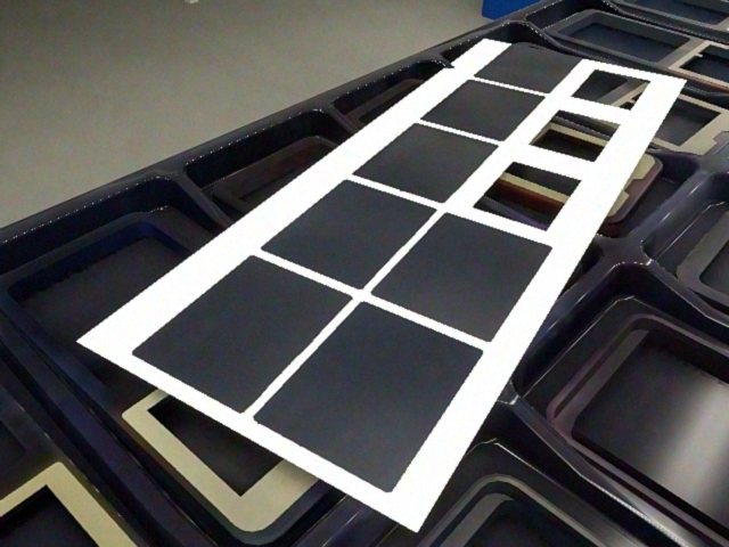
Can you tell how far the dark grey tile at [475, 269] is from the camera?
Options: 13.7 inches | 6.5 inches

6.5 inches

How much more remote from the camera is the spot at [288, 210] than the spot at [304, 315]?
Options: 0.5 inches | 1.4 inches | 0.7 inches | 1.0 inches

1.4 inches

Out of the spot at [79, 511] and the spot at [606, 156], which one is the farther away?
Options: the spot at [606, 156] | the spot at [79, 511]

the spot at [606, 156]

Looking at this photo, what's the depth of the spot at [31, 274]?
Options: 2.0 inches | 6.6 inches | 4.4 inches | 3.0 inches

6.6 inches

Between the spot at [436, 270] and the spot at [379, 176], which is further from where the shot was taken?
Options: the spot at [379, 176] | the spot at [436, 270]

the spot at [379, 176]

